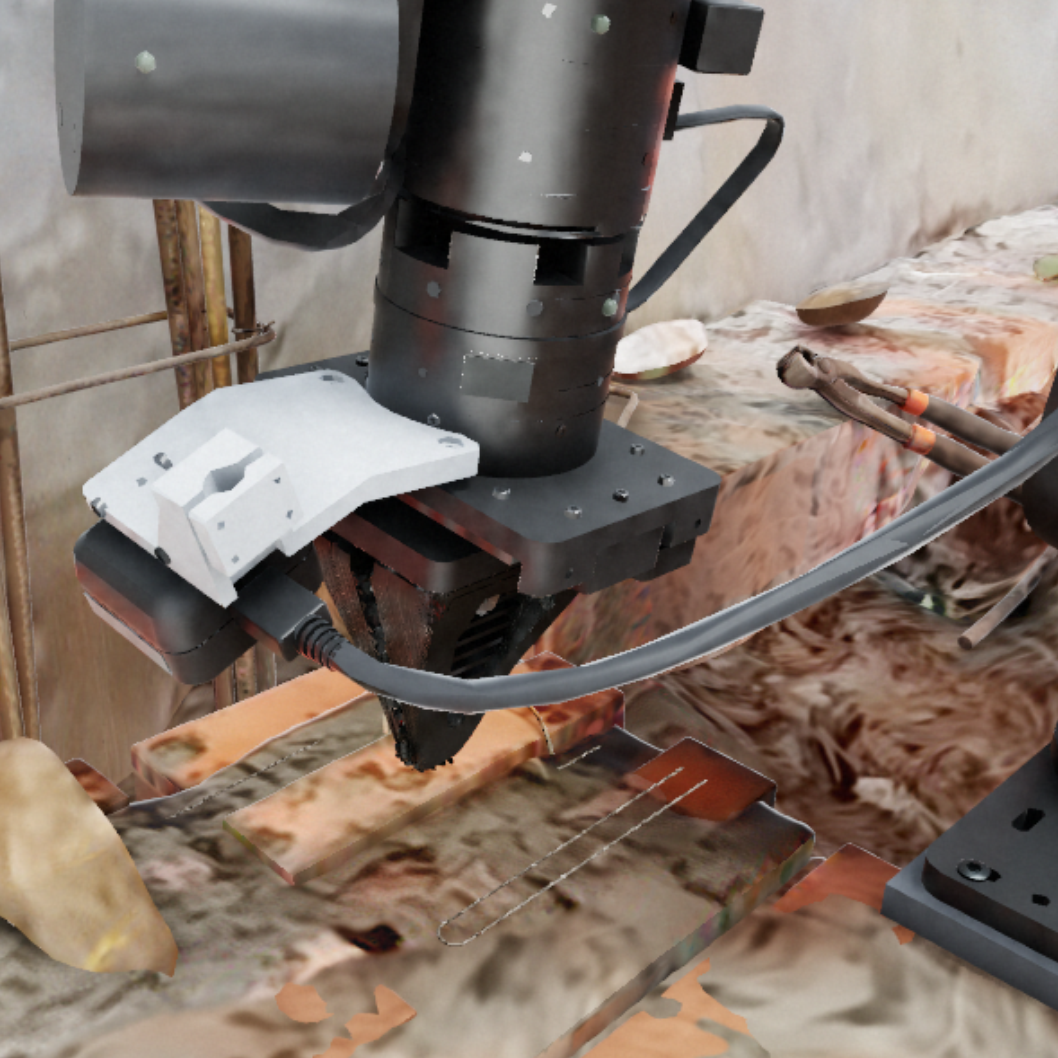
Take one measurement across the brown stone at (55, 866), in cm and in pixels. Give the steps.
Real size: about 4.3 cm
Endpoints: (22, 932), (90, 797)
Apparent size = sqrt((90 - 22)^2 + (932 - 797)^2) = 151 px
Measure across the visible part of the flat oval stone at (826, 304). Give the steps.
Real size: about 5.7 cm
Endpoints: (795, 308), (883, 298)
Apparent size = sqrt((883 - 795)^2 + (308 - 298)^2) = 89 px
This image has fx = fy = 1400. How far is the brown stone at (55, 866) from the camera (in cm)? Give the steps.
Distance = focal length * real size / apparent size = 1400 * 4.3 / 151 = 39.9 cm
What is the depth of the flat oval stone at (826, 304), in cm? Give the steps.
Distance = focal length * real size / apparent size = 1400 * 5.7 / 89 = 89.7 cm
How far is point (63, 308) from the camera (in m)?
0.634
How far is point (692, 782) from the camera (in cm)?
49.0
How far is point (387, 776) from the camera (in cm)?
48.1
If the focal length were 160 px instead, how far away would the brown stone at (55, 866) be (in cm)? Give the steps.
Distance = focal length * real size / apparent size = 160 * 4.3 / 151 = 4.6 cm
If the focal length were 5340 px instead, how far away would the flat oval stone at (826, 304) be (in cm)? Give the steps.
Distance = focal length * real size / apparent size = 5340 * 5.7 / 89 = 342.0 cm
